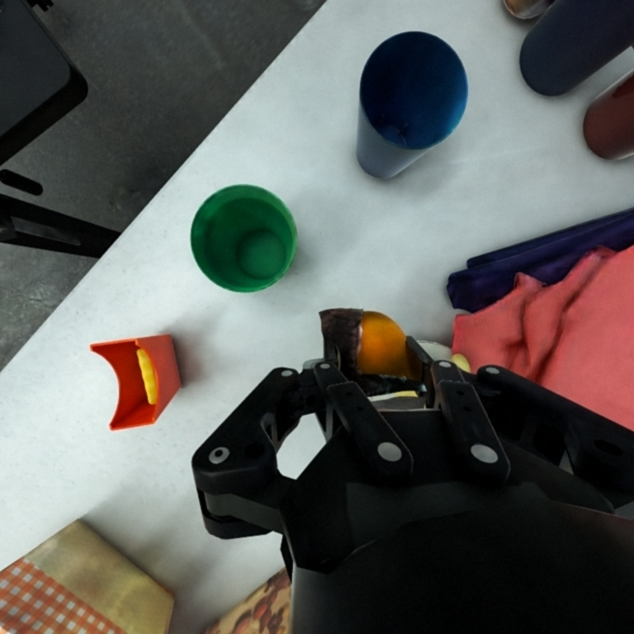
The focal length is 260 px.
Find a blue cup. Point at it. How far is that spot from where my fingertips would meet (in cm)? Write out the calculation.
Where the fingertips would meet: at (367, 349), depth ≈ 17.2 cm
Blue cup: at (408, 117), depth ≈ 24.6 cm
Ahead = object depth - fingertip depth = 24.6 - 17.2 = 7.4 cm
Right of the fingertips ≈ 5.5 cm
Down from the fingertips ≈ -21.0 cm
Distance = sqrt(ahead^2 + right^2 + down^2) = sqrt(7.4^2 + 5.5^2 + (-21.0)^2) = 22.9 cm
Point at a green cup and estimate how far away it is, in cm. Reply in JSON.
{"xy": [249, 230], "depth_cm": 26.4}
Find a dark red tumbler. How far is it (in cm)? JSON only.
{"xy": [626, 121], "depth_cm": 23.5}
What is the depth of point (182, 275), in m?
0.272
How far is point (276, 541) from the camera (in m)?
0.302
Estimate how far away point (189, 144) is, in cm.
107.4
